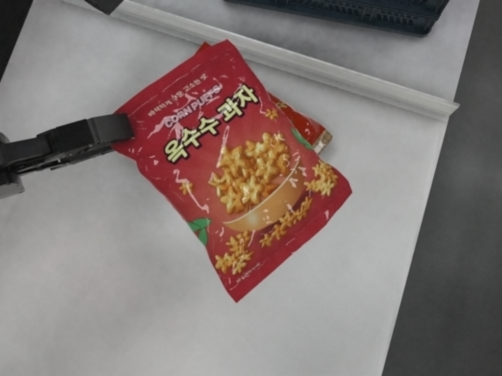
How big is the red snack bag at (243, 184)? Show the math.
Actual size ~ 23.3 cm
Opposite edges: (156, 80), (298, 249)
Size in pixels = sqrt((298 - 156)**2 + (249 - 80)**2) = 221 px
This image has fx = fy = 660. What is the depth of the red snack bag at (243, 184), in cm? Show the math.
Distance = focal length * actual size / size in pixels = 660 * 23.3 / 221 = 69.6 cm
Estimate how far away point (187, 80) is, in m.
0.70
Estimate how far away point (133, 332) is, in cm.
84.4
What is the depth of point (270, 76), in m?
0.91
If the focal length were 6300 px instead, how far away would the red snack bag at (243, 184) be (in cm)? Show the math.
Distance = focal length * actual size / size in pixels = 6300 * 23.3 / 221 = 664.2 cm
